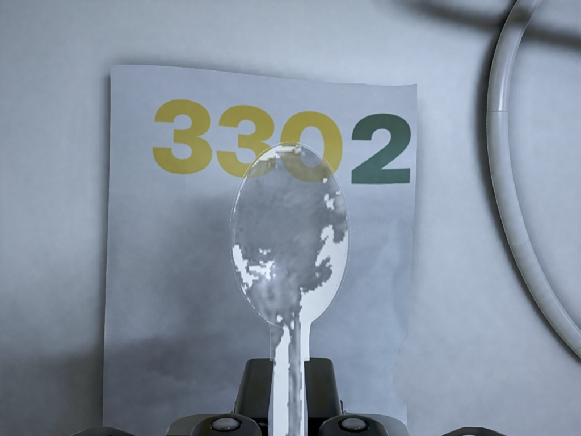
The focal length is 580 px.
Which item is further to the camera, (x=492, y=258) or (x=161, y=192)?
(x=492, y=258)

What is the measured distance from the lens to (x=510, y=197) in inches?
8.90

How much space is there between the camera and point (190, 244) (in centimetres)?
21.8

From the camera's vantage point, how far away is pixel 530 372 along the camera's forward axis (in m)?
0.242

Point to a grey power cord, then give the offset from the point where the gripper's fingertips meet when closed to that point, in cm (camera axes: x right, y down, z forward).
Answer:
(521, 10), offset (8.8, -12.4, 7.9)

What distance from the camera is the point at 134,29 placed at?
22.5 centimetres

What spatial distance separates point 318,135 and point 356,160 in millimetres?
18

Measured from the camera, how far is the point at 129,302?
0.223 m

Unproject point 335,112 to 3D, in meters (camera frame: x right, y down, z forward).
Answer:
(0.017, -0.041, 0.226)

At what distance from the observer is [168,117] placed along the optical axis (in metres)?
0.215

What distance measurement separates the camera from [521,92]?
0.233 meters

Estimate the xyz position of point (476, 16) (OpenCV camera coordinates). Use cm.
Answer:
(7.4, -8.0, 23.0)

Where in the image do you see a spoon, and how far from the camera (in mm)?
[290,241], 138 mm

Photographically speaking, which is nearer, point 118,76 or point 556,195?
point 118,76

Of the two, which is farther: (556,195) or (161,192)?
(556,195)

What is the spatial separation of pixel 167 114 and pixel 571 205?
16.6 centimetres

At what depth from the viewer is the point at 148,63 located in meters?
0.226

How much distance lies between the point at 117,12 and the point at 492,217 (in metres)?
0.170

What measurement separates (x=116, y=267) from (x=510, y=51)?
0.171m
